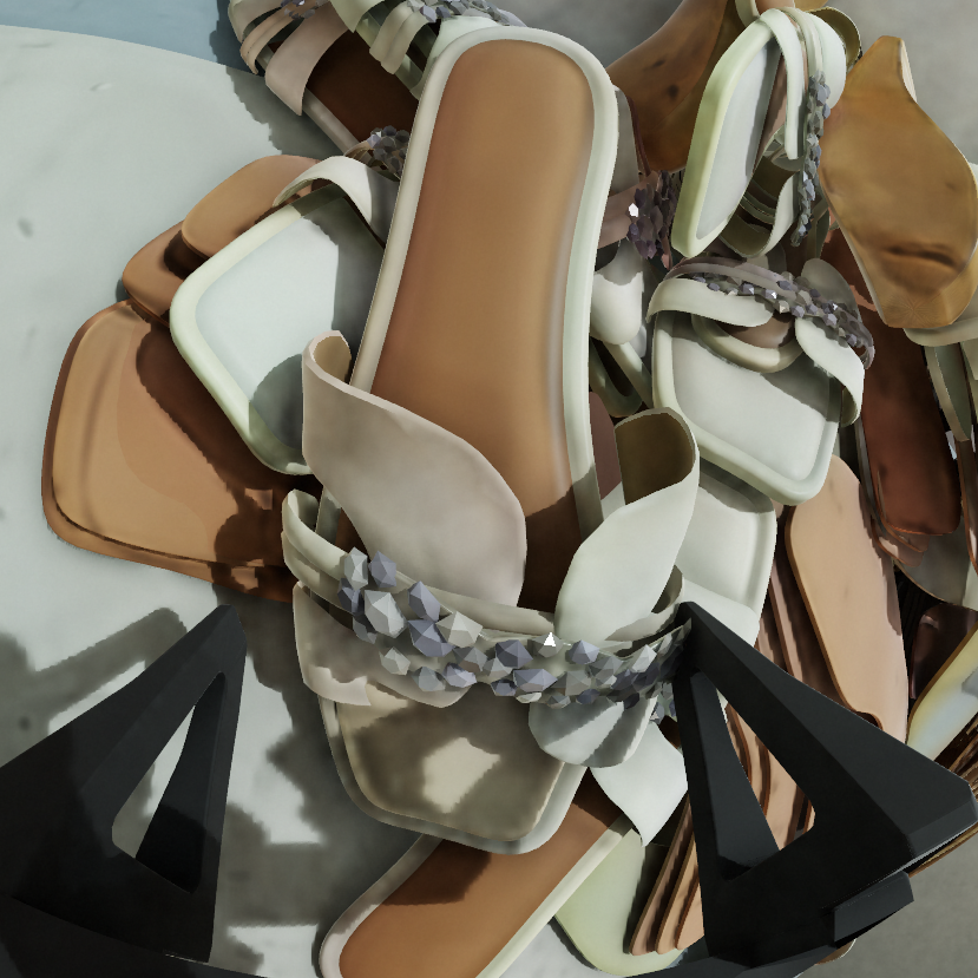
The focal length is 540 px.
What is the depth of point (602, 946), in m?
0.174
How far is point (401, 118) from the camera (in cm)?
20.4
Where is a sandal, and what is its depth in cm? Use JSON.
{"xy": [455, 400], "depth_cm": 12.8}
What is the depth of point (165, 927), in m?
0.062
